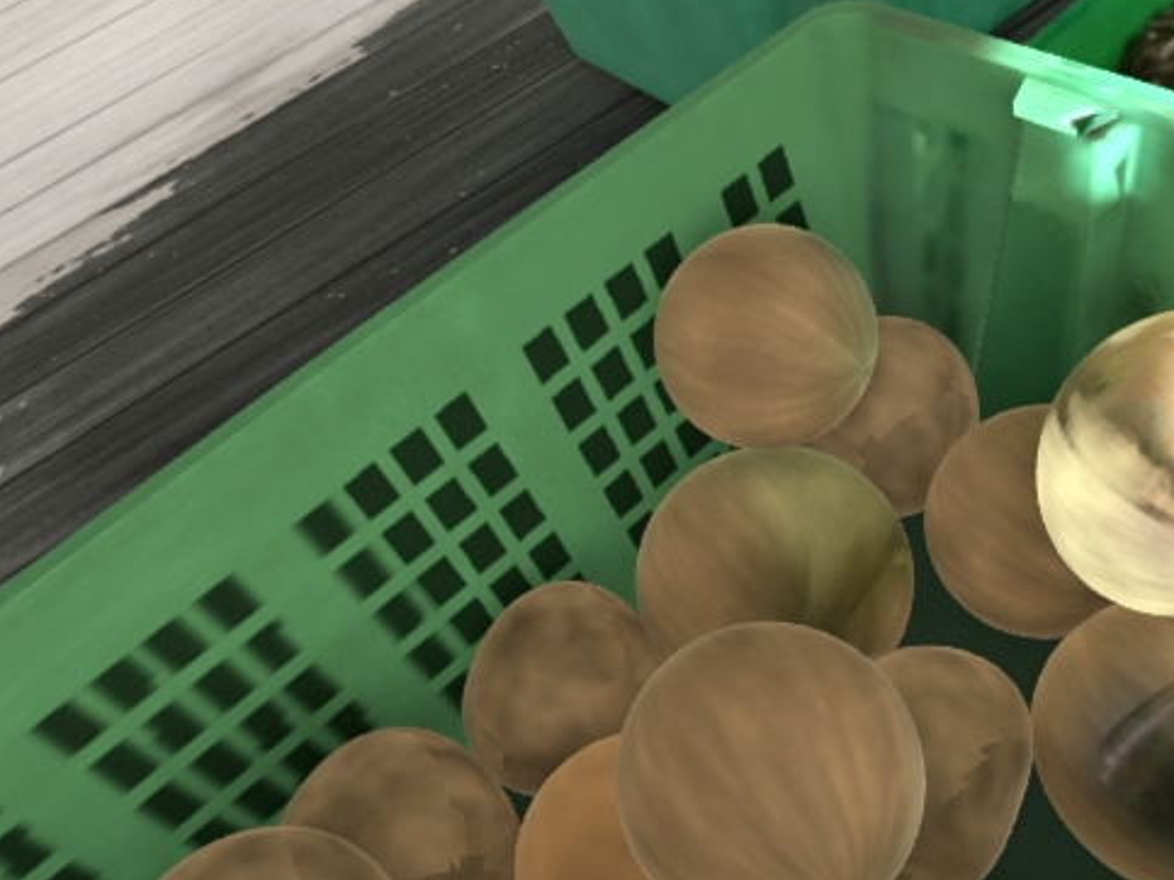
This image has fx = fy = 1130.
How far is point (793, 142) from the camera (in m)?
0.535
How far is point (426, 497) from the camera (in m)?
0.489
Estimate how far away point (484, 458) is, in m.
0.500
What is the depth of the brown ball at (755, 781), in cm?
35.6
